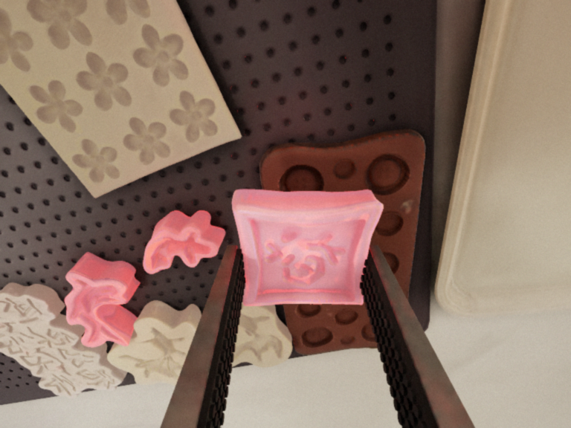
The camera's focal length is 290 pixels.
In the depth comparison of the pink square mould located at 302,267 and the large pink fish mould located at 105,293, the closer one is the pink square mould.
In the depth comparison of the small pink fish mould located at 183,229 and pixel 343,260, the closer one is pixel 343,260.
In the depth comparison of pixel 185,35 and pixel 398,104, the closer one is pixel 185,35.
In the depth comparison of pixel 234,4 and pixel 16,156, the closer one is pixel 234,4.
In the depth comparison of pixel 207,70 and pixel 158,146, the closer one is pixel 207,70.
